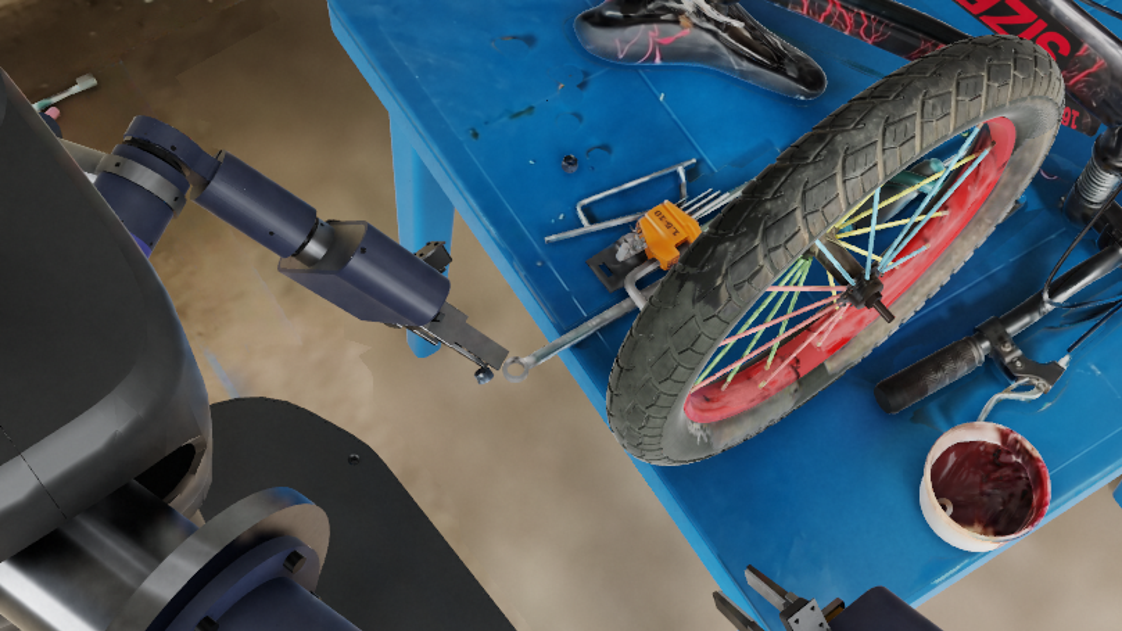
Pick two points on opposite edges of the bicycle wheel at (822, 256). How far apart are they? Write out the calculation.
Real size ≈ 41.1 cm
Edge pixels: (622, 446), (1043, 48)
Apparent size = √((1043 − 622)² + (446 − 48)²) = 579 px
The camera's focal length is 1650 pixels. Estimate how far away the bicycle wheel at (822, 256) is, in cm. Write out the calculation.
Depth = focal length × real size / apparent size = 1650 × 41.1 / 579 = 117.1 cm
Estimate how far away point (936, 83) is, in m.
1.09
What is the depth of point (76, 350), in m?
0.76
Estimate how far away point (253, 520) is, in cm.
76.7
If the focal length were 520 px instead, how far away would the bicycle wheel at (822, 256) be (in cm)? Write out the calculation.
Depth = focal length × real size / apparent size = 520 × 41.1 / 579 = 36.9 cm
